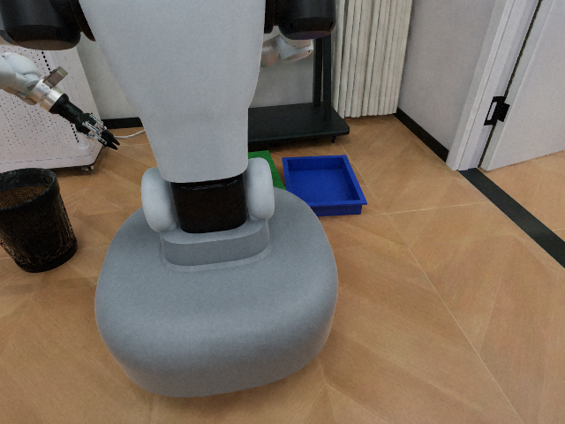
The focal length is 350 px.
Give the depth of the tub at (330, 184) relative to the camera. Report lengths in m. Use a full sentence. The tub at (330, 184) is at a depth of 1.5 m.
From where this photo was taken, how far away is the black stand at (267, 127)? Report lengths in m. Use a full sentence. Judging by eye, the black stand at (267, 127) is 1.8 m from the camera.
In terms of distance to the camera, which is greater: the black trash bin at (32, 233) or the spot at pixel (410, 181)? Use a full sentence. Of the black trash bin at (32, 233) and the spot at pixel (410, 181), the one with the larger depth is the spot at pixel (410, 181).
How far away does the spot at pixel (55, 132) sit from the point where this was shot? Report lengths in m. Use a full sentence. Judging by eye, the spot at pixel (55, 132) is 1.5 m from the camera.
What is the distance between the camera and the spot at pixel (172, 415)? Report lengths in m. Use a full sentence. From the viewpoint of this photo, the spot at pixel (172, 415) is 0.8 m away.
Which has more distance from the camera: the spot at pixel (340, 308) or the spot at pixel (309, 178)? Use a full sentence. Of the spot at pixel (309, 178) and the spot at pixel (340, 308), the camera is farther from the spot at pixel (309, 178).
